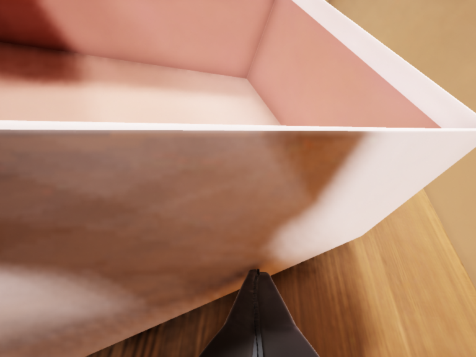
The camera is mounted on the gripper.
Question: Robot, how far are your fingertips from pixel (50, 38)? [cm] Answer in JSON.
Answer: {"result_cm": 19.9}

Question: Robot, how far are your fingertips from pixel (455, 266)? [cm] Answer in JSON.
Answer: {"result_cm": 19.9}

